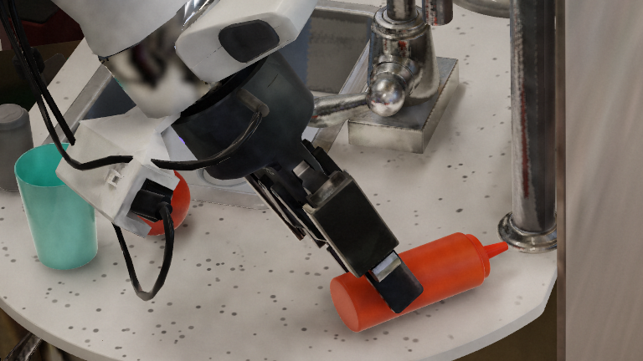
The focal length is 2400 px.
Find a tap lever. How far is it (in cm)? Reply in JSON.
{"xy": [380, 90], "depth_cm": 151.7}
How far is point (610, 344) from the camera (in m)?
1.644
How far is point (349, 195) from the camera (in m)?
1.309
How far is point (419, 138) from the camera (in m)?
1.541
